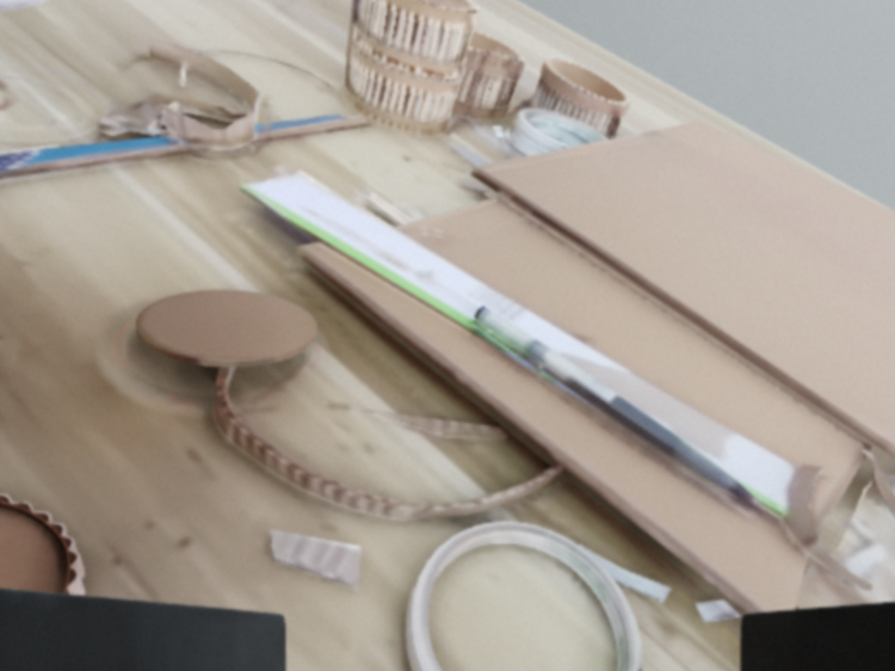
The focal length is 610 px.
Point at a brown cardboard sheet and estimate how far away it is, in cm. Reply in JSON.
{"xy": [742, 400], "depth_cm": 34.2}
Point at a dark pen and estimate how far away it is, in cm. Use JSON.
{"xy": [606, 400], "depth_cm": 28.8}
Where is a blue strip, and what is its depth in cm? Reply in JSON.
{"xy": [73, 155], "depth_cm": 33.9}
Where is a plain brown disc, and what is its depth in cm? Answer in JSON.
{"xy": [272, 322], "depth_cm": 28.6}
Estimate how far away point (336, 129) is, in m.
0.48
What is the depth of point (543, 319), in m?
0.34
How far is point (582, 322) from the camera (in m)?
0.35
